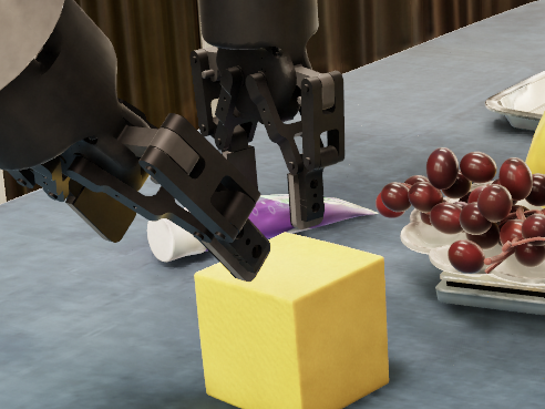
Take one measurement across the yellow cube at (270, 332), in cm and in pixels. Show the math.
Physical size ≈ 9.6 cm
Edge pixels: (200, 336), (386, 326)
Size in pixels = √((386 - 200)² + (336 - 326)²) = 186 px
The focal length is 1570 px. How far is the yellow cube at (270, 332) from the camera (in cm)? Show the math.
Distance = focal length × physical size / size in pixels = 1570 × 9.6 / 186 = 81.0 cm
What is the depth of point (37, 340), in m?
0.91
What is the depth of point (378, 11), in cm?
169.1
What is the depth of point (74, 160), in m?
0.67
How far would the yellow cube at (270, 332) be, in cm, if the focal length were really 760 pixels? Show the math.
Distance = focal length × physical size / size in pixels = 760 × 9.6 / 186 = 39.2 cm
